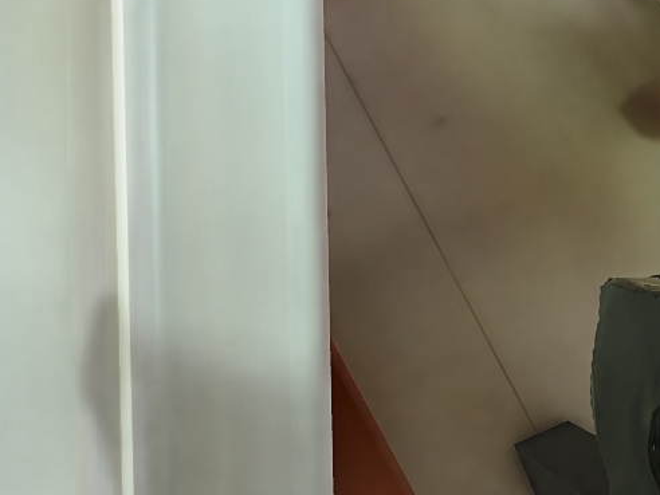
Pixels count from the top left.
For the fingers to point straight at pixel (6,183), how much horizontal and vertical travel is needed, in metres?
Answer:
The move is 0.031 meters left and 0.009 meters up.
